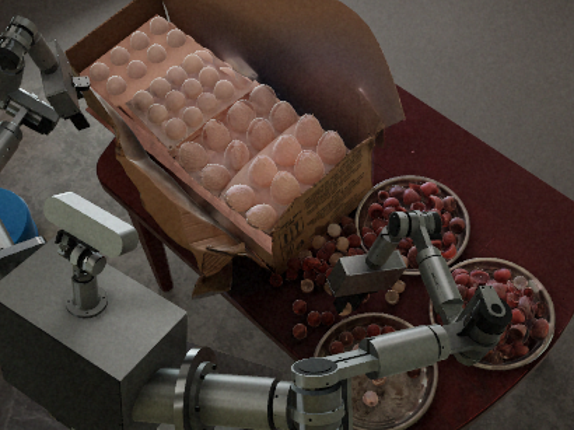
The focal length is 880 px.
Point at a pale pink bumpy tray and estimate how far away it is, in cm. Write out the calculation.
Pixel: (210, 93)
Endpoints: (147, 126), (222, 70)
Size in the image = √((222 − 147)² + (126 − 70)²) = 94 px
Physical size ≈ 23.5 cm
Depth = focal length × physical size ÷ size in the image = 880 × 23.5 ÷ 94 = 220.0 cm
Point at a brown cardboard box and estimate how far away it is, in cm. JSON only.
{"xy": [360, 105], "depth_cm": 197.4}
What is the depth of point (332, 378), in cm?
133.4
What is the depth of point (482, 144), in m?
2.181
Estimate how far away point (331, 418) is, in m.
1.334
